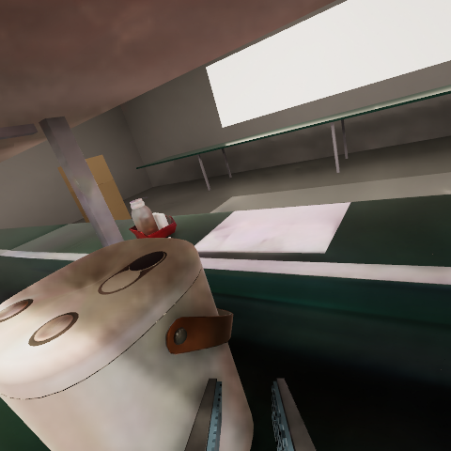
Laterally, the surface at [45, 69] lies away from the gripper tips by 257 mm to the left.
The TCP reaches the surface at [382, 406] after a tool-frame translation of 135 mm to the right, 71 mm down and 102 mm forward.
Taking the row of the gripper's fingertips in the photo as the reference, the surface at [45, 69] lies above it.
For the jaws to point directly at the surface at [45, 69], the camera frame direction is up.
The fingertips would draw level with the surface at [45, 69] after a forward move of 180 mm.
